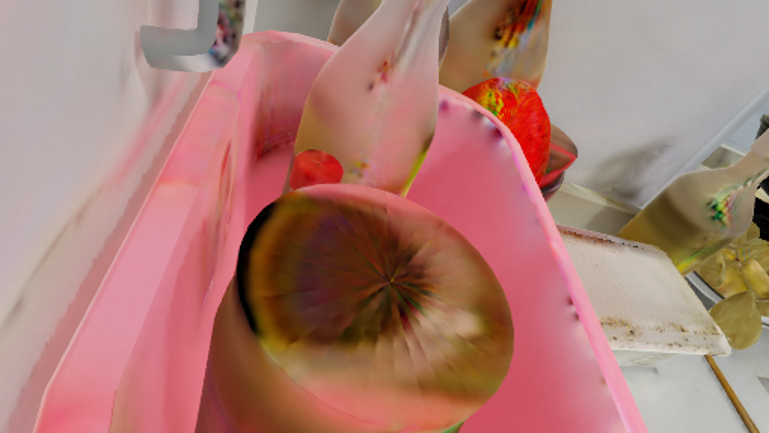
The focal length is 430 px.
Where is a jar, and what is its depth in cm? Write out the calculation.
Location: (425, 334)
Endpoints: (210, 341), (459, 429)
Size in pixels = √((459 − 210)² + (429 − 341)²) = 264 px
Real size ≈ 7.0 cm
Distance = focal length × real size ÷ size in pixels = 430 × 7.0 ÷ 264 = 11.4 cm
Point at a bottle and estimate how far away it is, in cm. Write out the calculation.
Location: (677, 211)
Endpoints: (687, 172), (744, 232)
Size in pixels = √((744 − 687)² + (232 − 172)²) = 83 px
Real size ≈ 8.0 cm
Distance = focal length × real size ÷ size in pixels = 430 × 8.0 ÷ 83 = 41.4 cm
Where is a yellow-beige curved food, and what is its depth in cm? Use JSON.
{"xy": [756, 246], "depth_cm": 55.7}
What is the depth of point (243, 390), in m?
0.107
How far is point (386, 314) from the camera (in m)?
0.114
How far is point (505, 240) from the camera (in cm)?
23.6
